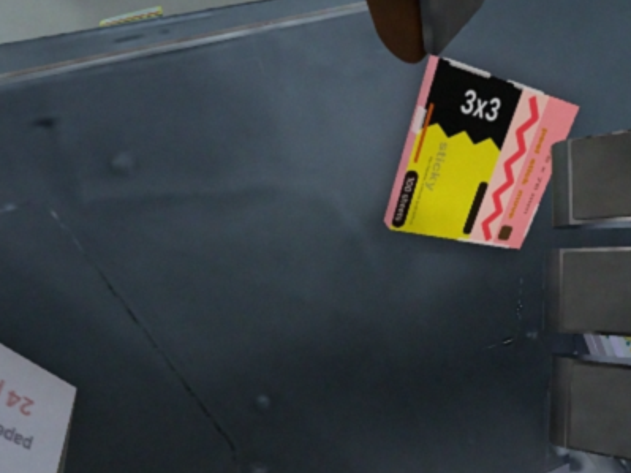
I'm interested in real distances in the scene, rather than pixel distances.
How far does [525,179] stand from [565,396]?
0.400 ft

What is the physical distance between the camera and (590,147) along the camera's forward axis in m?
0.130

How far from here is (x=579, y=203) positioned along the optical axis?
13.1cm

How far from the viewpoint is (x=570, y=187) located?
0.444 feet

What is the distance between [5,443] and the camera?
199 millimetres

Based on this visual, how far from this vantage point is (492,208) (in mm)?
218

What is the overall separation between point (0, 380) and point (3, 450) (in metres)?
0.029

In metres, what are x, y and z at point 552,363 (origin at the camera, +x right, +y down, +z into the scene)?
(0.079, 0.042, 0.133)

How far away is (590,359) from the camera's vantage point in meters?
0.125

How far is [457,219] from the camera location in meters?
0.218

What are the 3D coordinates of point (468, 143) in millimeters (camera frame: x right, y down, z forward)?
(73, -43, 203)

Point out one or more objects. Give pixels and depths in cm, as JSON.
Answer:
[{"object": "sticky note pack", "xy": [451, 165], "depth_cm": 20.6}]

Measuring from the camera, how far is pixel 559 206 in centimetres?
13.8
